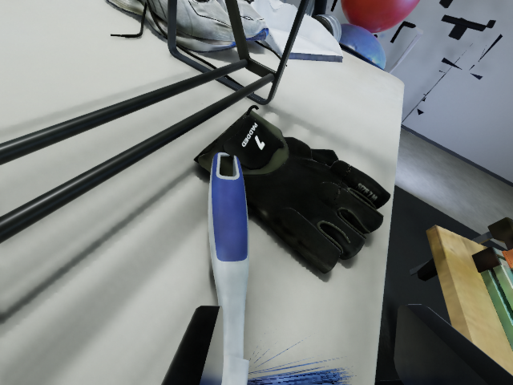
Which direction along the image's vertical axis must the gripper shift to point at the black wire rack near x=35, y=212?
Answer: up
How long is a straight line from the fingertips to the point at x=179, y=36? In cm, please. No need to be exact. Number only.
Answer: 43
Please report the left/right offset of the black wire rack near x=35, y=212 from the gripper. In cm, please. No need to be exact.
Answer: left by 11
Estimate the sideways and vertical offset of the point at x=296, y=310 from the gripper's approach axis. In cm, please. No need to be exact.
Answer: right by 1 / down by 5
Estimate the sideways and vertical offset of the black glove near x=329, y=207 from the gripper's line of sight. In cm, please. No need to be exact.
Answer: right by 5 / up by 2
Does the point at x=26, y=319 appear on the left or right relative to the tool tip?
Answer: left
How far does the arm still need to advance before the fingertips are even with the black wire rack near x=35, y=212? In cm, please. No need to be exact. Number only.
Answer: 4
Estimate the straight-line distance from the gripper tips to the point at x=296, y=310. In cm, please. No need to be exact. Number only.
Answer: 9
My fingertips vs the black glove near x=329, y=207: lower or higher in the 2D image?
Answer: lower
